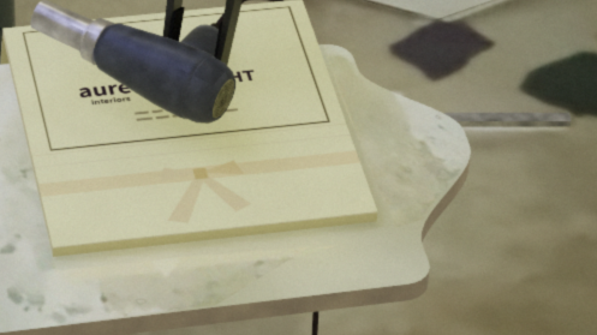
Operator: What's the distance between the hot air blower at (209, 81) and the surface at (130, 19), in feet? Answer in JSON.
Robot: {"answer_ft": 0.7}
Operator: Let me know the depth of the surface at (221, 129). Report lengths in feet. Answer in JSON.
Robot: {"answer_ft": 9.7}
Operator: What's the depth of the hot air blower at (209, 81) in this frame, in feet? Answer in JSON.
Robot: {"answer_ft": 9.5}
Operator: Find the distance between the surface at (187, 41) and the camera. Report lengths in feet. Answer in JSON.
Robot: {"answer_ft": 9.8}
